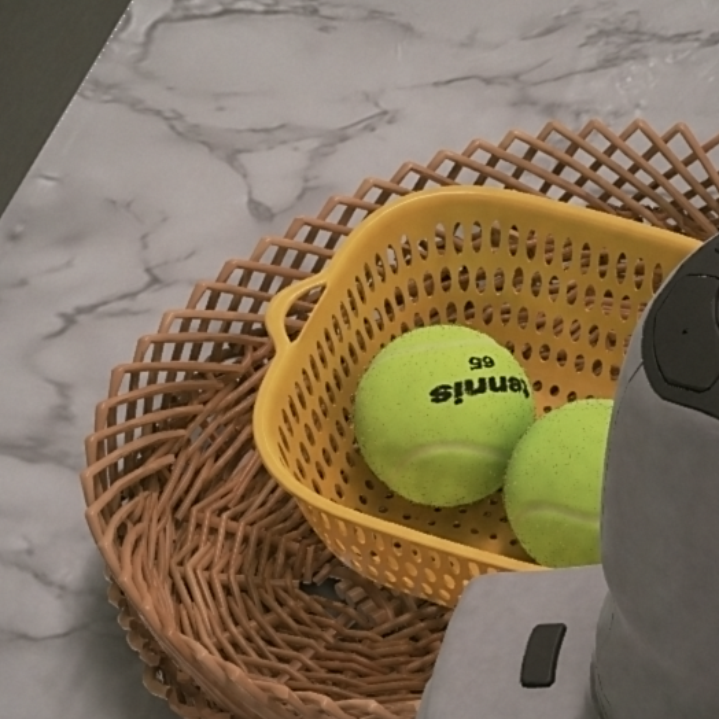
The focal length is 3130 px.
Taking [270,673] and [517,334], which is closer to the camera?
[270,673]

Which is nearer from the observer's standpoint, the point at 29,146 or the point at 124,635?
the point at 124,635

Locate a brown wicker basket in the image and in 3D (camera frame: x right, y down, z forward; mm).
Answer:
(294, 686), at (-22, 109, 1043)

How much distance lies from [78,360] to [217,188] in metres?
0.103

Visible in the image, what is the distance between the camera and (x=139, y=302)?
118.4 cm

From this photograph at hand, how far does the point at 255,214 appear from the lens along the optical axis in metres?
1.215

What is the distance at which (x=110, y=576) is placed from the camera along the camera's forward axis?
1046mm

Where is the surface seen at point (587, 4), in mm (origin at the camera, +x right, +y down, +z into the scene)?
(94, -146, 1294)

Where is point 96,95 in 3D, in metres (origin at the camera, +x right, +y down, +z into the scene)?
(-0.106, -0.106, 1.264)

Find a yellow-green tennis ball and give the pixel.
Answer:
[445, 379]

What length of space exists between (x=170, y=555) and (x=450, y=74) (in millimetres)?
283

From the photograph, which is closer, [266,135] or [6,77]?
[266,135]

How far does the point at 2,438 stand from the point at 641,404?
46.8 cm

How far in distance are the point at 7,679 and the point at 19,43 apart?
0.771m

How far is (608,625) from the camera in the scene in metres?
0.791

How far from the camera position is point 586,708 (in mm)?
805

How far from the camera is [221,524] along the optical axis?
1088mm

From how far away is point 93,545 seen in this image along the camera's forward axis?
1104 millimetres

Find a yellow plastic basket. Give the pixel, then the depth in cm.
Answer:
(568, 222), 109.2 cm

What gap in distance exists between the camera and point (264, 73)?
4.169 ft
